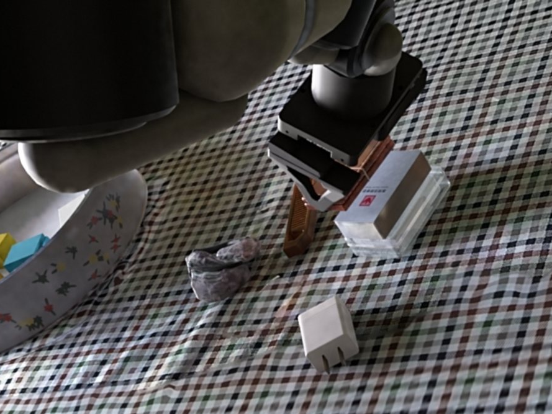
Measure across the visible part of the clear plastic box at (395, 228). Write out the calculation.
Actual span ≈ 9.1 cm
Edge pixels: (363, 256), (450, 183)
Span in pixels = √((450 − 363)² + (256 − 183)²) = 114 px
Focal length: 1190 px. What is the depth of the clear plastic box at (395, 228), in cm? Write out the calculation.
Distance = focal length × actual span / span in pixels = 1190 × 9.1 / 114 = 95.0 cm
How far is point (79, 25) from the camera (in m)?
0.40
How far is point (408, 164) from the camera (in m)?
0.93
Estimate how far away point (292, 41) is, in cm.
50.6
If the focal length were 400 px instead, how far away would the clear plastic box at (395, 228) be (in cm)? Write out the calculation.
Distance = focal length × actual span / span in pixels = 400 × 9.1 / 114 = 31.9 cm
